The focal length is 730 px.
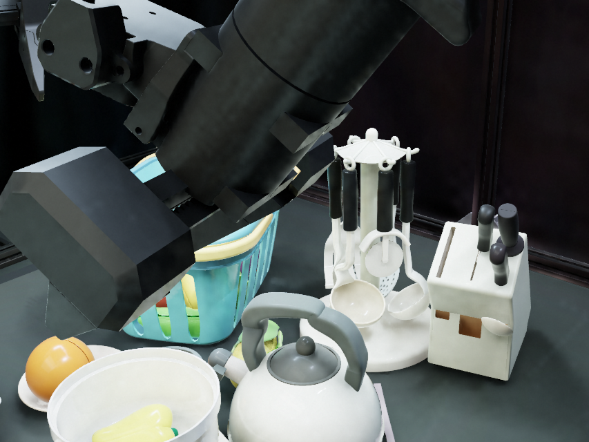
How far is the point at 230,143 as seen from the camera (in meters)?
0.279

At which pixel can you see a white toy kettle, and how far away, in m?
(344, 412), 0.546 m

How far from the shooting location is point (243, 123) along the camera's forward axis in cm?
27.4

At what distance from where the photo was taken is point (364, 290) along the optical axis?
0.708 metres

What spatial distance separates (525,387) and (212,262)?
0.299m

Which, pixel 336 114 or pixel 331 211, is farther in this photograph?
pixel 331 211

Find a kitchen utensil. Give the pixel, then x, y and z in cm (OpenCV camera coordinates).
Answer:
[419,301], at (11.7, 7.5, 68.6)

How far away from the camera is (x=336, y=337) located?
1.777 ft

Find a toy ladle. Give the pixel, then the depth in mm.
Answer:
(355, 292), 710 mm

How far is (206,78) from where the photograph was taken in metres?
0.278

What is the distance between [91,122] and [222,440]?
73.1 cm

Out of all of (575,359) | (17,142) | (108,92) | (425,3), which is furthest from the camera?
(17,142)

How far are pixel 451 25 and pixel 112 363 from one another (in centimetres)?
40.1

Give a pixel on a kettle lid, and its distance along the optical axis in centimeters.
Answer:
(324,364), 56.1 centimeters

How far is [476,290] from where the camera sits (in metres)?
0.606

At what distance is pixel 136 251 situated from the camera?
0.796 ft

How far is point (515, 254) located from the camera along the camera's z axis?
0.610 m

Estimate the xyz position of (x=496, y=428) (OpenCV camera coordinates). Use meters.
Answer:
(0.165, 0.170, 0.600)

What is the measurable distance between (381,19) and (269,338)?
0.443 meters

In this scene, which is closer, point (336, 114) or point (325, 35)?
point (325, 35)

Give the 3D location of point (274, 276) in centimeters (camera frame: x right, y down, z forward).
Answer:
(-2.3, 6.5, 85.5)
